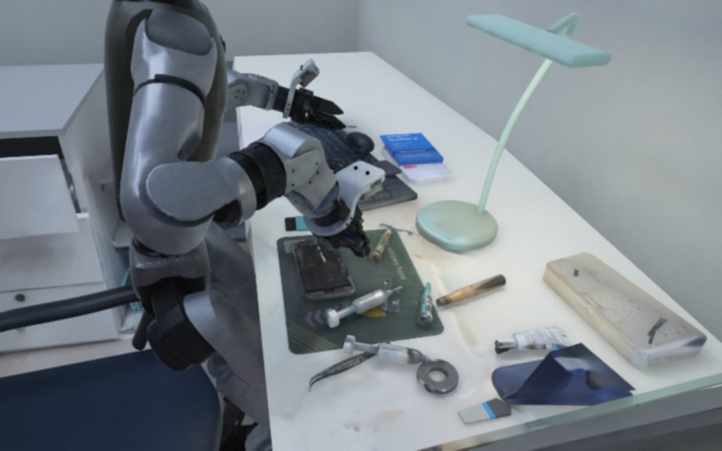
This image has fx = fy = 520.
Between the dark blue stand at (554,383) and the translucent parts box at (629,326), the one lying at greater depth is the translucent parts box.
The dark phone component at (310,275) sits 765 mm from the camera.
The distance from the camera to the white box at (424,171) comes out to 1061 mm.
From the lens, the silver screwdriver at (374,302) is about 704 mm away.
